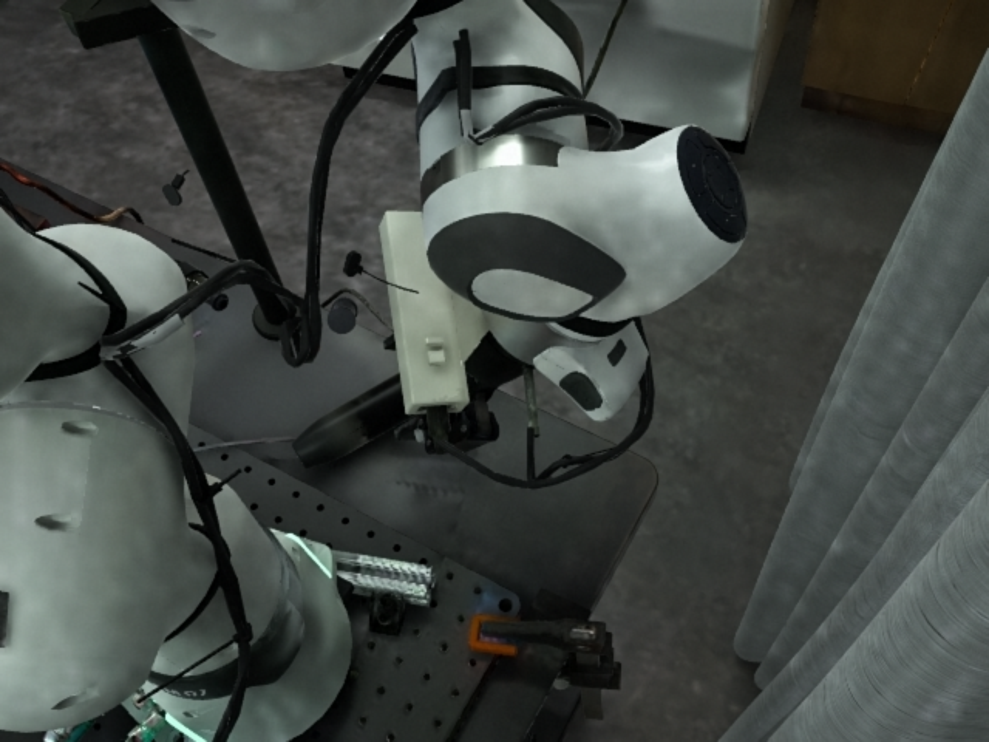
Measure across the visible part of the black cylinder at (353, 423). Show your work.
Physical size ≈ 3.7 cm
Edge pixels: (343, 405), (364, 443)
Apparent size = √((364 - 343)² + (443 - 405)²) = 43 px
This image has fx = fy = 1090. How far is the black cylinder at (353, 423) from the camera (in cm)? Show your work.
Distance = focal length × physical size / apparent size = 1090 × 3.7 / 43 = 93.8 cm
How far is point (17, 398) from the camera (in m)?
0.487
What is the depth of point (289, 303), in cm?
56.8
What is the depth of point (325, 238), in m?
2.093
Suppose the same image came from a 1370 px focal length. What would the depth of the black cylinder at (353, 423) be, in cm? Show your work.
Distance = focal length × physical size / apparent size = 1370 × 3.7 / 43 = 117.9 cm
